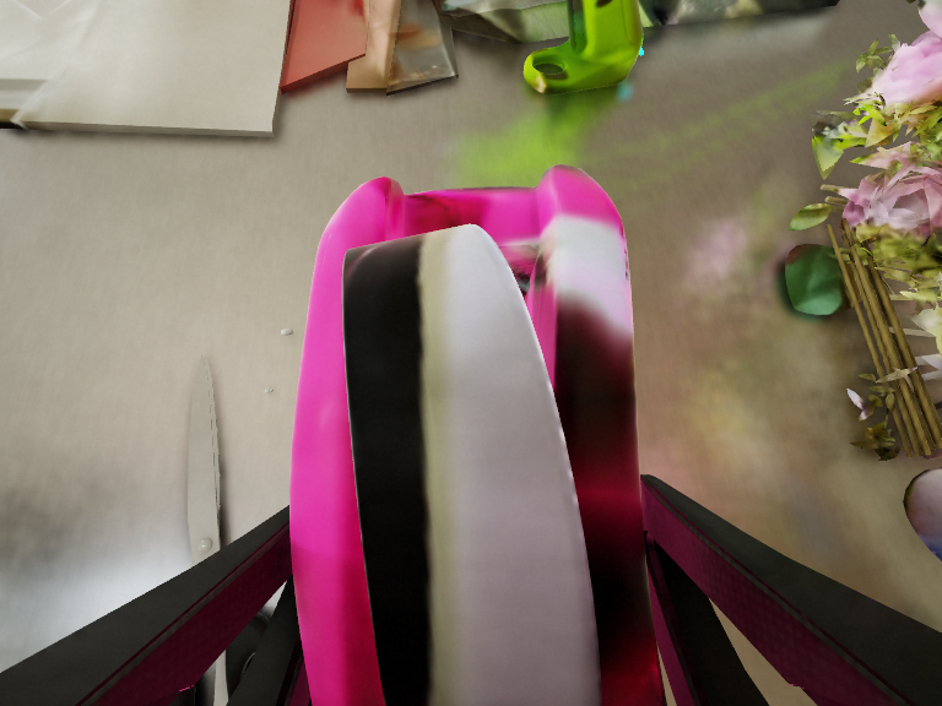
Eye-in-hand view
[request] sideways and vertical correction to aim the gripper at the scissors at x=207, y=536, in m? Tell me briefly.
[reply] 0.140 metres left and 0.099 metres down in the gripper frame.
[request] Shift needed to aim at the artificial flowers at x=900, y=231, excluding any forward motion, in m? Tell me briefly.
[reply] The offset is 0.255 metres right and 0.042 metres up.
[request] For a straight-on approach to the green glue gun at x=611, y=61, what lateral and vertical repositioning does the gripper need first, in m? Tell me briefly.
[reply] Move the gripper 0.106 metres right and 0.157 metres up.
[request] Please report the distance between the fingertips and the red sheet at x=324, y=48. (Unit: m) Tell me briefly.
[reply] Approximately 0.390 metres.
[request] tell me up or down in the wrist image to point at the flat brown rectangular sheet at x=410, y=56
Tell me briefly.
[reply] Looks like up.
